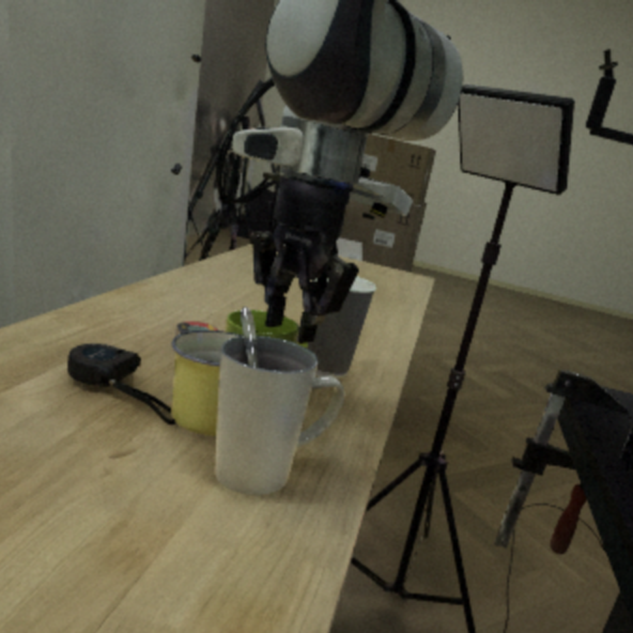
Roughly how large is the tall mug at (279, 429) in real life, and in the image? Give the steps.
Real size ≈ 13.9 cm
Endpoints: (277, 490), (283, 340)
Size in the image = √((283 − 277)² + (490 − 340)²) = 150 px
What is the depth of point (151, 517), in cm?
46.3
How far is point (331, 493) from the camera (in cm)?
55.1
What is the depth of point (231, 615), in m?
0.390
